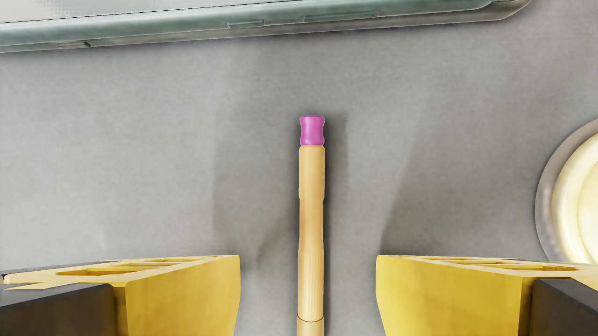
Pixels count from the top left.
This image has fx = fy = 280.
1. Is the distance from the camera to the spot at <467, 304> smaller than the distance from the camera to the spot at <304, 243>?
Yes.
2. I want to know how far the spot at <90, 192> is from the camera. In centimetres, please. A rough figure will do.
9 cm.
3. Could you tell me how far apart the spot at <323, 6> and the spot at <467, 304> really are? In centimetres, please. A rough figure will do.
7 cm.
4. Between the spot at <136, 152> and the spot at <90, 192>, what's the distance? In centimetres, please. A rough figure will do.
2 cm.
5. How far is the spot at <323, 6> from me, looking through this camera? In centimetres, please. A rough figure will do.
7 cm.
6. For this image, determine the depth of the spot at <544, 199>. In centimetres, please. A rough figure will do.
9 cm.
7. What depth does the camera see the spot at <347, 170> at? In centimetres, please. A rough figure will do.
9 cm.
